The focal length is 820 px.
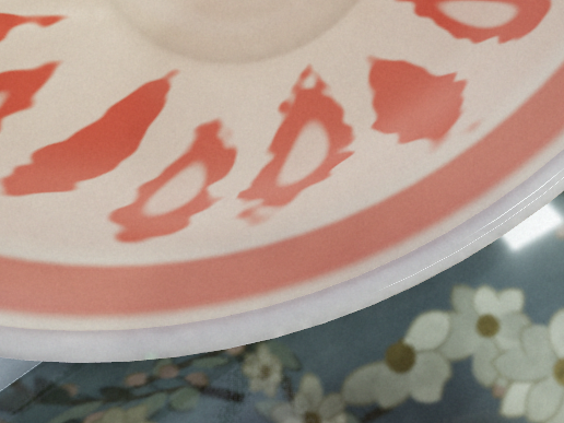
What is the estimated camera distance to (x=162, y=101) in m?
0.11

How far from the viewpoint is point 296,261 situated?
0.226 ft

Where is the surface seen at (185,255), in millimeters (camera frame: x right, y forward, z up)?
(-8, 74, -4)

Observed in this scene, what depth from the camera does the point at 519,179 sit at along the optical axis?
0.210ft

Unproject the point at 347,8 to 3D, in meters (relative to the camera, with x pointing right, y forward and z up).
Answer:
(0.010, 0.119, 0.030)

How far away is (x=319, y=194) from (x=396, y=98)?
0.073 feet

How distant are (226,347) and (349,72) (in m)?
0.05

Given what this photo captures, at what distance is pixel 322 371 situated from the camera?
0.388 feet

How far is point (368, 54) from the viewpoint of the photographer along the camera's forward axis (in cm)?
10.6

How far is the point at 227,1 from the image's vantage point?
12.5cm

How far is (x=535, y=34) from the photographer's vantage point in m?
0.08

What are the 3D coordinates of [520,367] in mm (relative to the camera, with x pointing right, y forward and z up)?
(34, 113, -22)

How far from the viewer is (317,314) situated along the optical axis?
6.4 centimetres

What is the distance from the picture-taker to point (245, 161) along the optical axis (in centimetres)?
9.7

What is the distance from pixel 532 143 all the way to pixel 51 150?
5.8 centimetres

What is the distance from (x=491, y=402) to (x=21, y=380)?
0.205 ft
